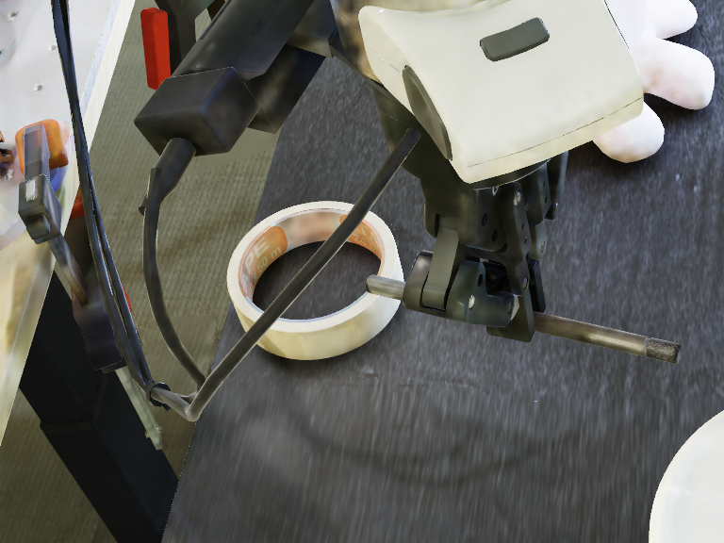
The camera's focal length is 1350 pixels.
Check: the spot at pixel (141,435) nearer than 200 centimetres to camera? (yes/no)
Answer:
yes
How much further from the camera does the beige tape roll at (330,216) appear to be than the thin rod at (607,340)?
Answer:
15.4 centimetres
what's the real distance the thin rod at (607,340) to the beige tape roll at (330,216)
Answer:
20.8 centimetres
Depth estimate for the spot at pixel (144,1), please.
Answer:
219.4 centimetres
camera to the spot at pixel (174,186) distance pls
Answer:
47.5 centimetres
